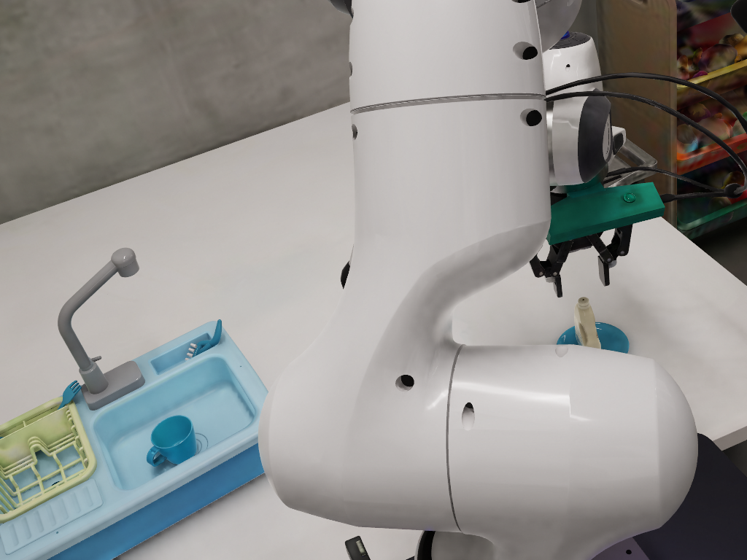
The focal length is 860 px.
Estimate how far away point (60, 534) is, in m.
1.034
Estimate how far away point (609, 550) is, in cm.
83.4
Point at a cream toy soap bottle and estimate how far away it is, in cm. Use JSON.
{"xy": [585, 315], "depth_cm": 115.4}
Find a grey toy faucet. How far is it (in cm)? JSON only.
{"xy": [111, 390], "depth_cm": 120.0}
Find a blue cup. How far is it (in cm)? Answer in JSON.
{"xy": [173, 434], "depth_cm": 119.3}
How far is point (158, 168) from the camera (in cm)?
194.6
